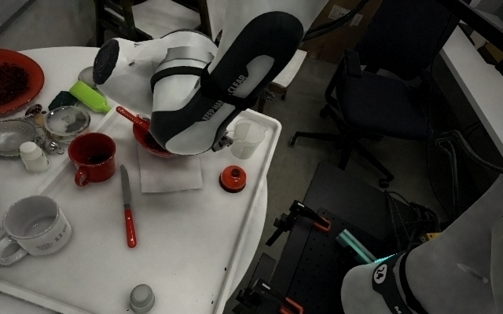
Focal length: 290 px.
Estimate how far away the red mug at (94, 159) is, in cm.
65.0
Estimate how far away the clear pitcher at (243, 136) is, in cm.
75.4
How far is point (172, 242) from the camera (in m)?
0.63
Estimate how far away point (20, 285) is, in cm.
51.9
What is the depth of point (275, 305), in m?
0.55
